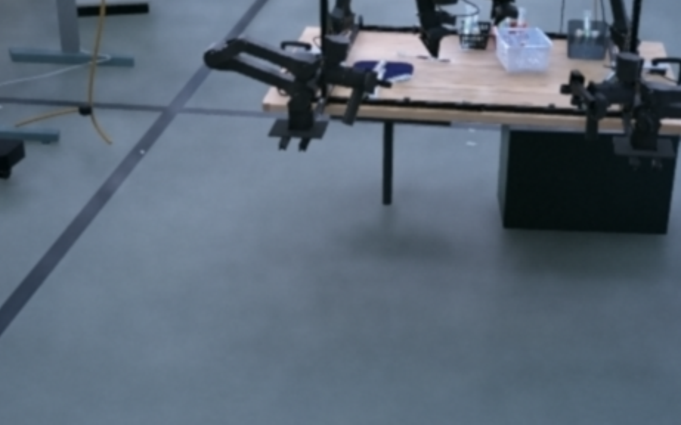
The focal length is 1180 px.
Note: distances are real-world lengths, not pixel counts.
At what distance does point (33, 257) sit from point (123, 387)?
3.079 feet

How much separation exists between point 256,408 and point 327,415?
206 millimetres

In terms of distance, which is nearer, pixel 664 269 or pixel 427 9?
pixel 427 9

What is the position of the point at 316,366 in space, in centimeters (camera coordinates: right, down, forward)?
(-7.1, 46.7, 357.0)

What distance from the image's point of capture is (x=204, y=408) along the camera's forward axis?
11.074 feet

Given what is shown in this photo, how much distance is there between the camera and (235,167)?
16.203 feet

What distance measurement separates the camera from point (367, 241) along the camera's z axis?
4.325 metres

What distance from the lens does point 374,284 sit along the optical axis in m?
4.034

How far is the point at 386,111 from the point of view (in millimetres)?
3435

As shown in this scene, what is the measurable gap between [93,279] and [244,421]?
1008 mm

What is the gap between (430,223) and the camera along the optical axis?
4458mm

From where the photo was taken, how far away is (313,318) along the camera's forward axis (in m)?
3.829

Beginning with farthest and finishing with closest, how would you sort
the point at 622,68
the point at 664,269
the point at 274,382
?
the point at 664,269 → the point at 274,382 → the point at 622,68

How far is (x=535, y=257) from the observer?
165.74 inches

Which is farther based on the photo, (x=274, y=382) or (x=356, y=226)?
(x=356, y=226)

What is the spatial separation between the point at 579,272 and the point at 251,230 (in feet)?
3.959

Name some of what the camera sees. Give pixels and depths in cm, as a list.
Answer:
- white basket (536, 62): 371.7 cm

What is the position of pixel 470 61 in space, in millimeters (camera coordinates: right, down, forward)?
(422, -491, 3835)
